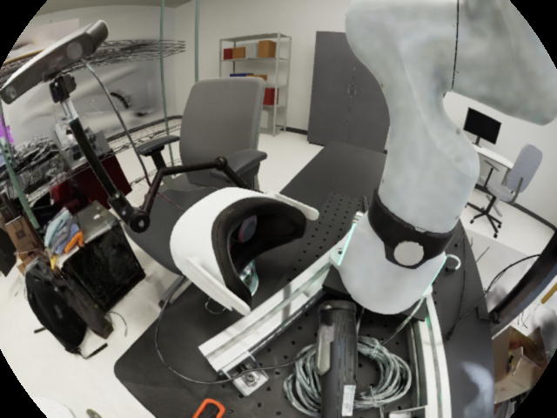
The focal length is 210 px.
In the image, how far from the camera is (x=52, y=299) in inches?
21.48

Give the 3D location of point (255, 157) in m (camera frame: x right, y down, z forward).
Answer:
(-0.076, -0.171, 0.693)

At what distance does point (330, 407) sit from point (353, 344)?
8.1 centimetres

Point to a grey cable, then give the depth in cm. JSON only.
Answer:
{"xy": [361, 401], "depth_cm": 16.5}

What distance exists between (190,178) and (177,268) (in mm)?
581

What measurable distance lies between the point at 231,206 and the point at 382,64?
0.23 m

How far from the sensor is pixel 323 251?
0.41 meters

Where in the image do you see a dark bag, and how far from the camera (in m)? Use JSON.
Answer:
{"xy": [102, 326], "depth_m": 0.711}

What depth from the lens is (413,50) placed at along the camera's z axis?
0.396ft

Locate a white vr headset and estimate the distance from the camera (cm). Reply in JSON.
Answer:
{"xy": [221, 221], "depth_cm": 24.0}

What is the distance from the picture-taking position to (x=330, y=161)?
2.719 ft

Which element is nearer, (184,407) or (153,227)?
(184,407)

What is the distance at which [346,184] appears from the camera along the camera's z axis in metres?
0.68

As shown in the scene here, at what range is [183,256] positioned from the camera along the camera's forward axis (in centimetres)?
22.0

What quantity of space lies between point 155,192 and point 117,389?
103.5 cm

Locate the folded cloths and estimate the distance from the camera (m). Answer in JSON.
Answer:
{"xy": [63, 231], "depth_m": 0.629}

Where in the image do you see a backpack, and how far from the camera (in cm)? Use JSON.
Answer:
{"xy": [66, 319], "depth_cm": 58.2}

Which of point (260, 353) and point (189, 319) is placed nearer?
point (260, 353)

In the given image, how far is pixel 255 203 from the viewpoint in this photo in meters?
0.28

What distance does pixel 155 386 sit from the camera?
18.5 centimetres

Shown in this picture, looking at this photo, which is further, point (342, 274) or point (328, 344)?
point (342, 274)

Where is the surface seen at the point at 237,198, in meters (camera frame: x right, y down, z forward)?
(-0.055, -0.014, 0.280)
